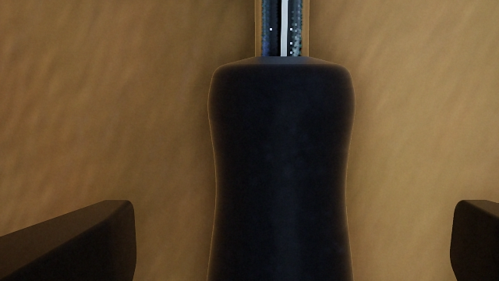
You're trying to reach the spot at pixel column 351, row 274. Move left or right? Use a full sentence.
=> To center on the spot at pixel column 351, row 274, the arm must translate right.
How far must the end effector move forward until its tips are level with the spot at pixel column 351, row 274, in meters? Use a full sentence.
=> Counting only the direction the gripper points, the spot at pixel column 351, row 274 is ahead of the jaw tips by 0.009 m.
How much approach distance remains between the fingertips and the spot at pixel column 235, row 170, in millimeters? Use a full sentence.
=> The gripper's remaining advance to be level with the spot at pixel column 235, row 170 is 7 mm.
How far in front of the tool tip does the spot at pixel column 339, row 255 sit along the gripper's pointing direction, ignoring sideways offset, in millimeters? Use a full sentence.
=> The spot at pixel column 339, row 255 lies ahead of the gripper tips, along the gripper axis, by 6 mm.
